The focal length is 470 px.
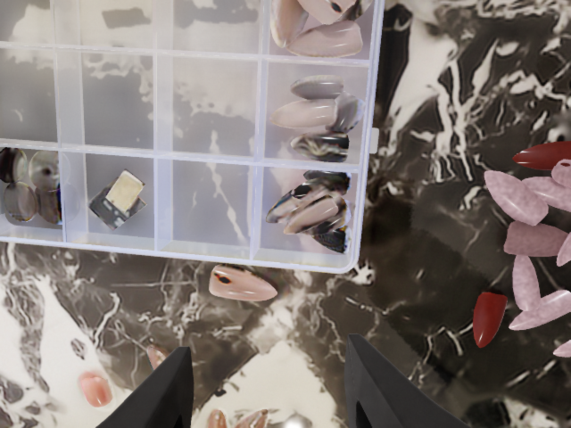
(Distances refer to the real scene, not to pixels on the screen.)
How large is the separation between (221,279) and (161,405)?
0.303 feet

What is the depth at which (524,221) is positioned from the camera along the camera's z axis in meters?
0.157

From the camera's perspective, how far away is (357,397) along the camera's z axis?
0.095 metres

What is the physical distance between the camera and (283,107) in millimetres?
156

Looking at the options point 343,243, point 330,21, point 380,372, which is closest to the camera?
point 380,372

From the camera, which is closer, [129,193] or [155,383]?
[155,383]

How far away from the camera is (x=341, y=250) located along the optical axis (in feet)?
0.533

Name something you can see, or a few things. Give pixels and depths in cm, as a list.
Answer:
- dark nail (328, 239): 16.2 cm
- cream-yellow rectangle (125, 192): 16.6 cm
- pale pink nail (252, 290): 17.2 cm
- mauve nail (522, 239): 15.6 cm

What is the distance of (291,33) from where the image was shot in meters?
0.149

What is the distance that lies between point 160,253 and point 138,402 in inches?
3.24

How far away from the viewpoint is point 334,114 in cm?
15.2

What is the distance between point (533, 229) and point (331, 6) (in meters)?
0.098

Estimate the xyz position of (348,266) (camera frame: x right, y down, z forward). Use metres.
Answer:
(0.020, 0.017, 0.151)

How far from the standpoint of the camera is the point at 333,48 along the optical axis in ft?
0.485

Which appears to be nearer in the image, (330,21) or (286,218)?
(330,21)

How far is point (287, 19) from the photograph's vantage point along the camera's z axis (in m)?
0.147

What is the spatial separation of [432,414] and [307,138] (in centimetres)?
10.4

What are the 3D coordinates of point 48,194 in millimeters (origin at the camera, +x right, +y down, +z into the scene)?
(-87, -7, 172)
